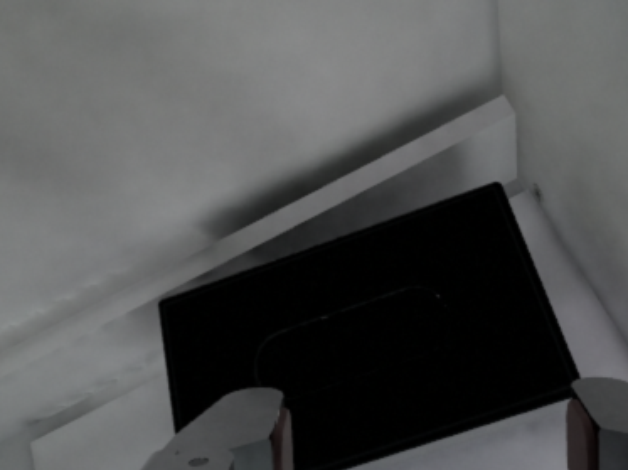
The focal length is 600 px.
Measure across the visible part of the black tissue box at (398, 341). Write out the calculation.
Real size ≈ 20.6 cm
Opposite edges: (173, 422), (545, 290)
Size in pixels = √((545 − 173)² + (422 − 290)²) = 395 px
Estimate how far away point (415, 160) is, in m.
0.366
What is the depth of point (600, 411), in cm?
17.9
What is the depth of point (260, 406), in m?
0.193
